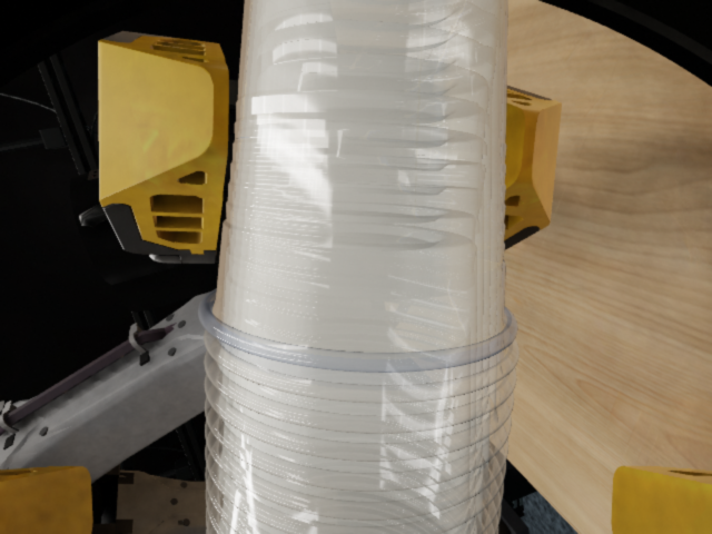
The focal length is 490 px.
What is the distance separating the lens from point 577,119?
9.21 inches

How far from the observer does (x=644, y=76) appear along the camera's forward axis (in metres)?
0.194

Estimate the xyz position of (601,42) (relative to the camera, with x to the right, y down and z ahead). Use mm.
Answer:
(106, -97, 209)

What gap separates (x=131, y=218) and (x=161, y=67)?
1.53 inches

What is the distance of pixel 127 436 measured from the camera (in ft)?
0.953

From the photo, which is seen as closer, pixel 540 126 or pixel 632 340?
pixel 540 126

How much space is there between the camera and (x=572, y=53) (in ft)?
0.743

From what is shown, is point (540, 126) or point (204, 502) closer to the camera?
point (540, 126)

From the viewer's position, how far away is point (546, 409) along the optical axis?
1.080 ft

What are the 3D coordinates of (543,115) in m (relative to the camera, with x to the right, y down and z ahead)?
(0.042, -0.034, 0.108)

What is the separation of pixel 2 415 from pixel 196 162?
0.279 meters

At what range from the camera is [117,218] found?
0.375 feet

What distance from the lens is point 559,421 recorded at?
0.318 metres

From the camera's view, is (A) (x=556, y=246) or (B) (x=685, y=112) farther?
(A) (x=556, y=246)

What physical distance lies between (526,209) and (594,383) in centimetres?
19.5

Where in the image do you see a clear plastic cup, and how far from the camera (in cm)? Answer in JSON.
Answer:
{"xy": [326, 216], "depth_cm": 7.9}

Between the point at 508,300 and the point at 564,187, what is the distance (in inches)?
4.21

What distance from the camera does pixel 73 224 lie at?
1.275 meters
